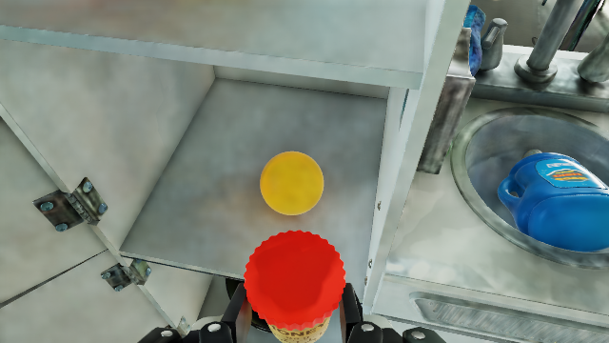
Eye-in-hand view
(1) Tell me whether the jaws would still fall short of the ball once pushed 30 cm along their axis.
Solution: No.
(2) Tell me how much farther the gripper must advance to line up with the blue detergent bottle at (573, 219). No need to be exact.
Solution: 8 cm.
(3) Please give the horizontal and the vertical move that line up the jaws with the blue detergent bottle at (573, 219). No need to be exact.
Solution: Right 19 cm and up 2 cm.
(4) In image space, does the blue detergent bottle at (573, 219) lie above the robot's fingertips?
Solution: Yes.
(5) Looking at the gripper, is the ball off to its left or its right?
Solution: Left.
